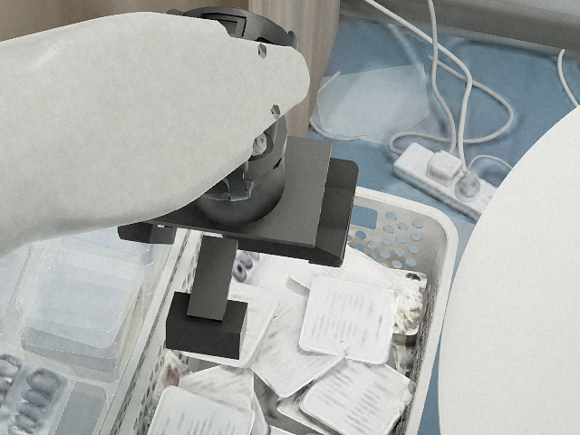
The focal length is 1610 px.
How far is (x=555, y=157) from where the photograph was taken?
127.9 centimetres

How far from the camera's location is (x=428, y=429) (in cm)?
203.8

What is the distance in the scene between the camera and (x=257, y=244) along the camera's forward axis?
935 mm

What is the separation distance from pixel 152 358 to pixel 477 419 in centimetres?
23.1

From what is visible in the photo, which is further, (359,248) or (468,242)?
(359,248)

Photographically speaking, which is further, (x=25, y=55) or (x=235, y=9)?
(x=235, y=9)

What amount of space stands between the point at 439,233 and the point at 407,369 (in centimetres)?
10.4

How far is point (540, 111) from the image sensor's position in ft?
7.77

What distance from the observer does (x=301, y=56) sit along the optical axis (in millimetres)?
798

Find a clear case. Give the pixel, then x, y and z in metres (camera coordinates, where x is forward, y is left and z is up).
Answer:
[49,288], at (1.100, 0.165, -0.049)

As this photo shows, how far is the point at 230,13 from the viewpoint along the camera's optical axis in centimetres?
80.2

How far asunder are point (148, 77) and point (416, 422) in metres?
0.45

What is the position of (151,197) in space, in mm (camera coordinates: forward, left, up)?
(704, 60, 9)

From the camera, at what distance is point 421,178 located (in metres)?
2.25

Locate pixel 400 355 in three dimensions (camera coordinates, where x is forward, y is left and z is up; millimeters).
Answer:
(1186, -81, -102)

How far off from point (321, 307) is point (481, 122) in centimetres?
123.1

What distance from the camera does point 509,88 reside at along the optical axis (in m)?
2.40

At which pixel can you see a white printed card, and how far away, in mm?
(333, 305), 1168 mm

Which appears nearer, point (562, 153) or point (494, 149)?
point (562, 153)
